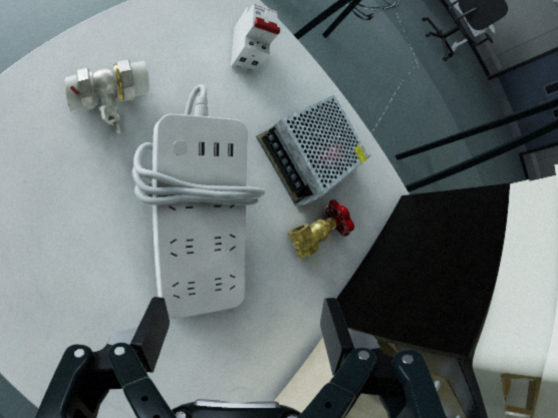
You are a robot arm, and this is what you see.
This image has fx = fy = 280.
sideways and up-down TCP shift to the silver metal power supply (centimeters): right: 8, up: 5
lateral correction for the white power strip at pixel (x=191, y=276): left
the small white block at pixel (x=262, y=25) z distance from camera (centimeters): 28
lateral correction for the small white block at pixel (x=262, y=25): right
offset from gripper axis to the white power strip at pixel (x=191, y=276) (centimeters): left: 5, down: 4
